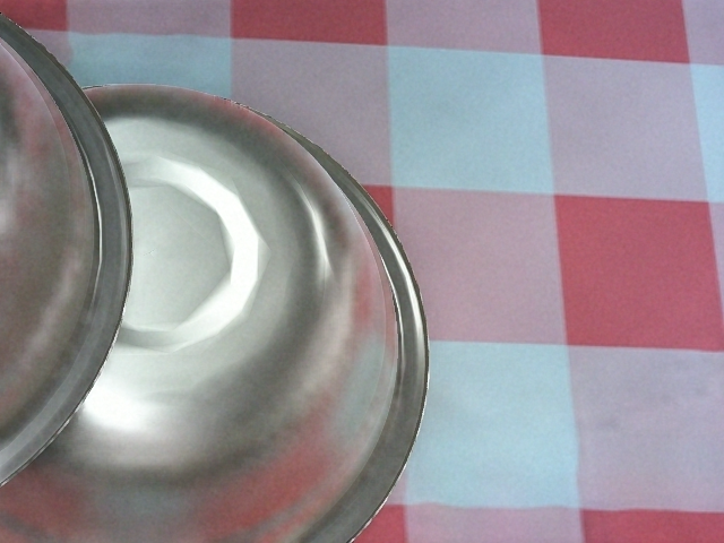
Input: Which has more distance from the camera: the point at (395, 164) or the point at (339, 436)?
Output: The point at (395, 164).
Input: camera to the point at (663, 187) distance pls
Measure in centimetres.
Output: 45.0 centimeters.
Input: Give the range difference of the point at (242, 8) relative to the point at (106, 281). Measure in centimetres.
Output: 8.9 centimeters.
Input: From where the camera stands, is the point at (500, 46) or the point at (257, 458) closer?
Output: The point at (257, 458).
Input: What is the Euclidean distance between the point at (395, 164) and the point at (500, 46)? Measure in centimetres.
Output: 4.6 centimeters.
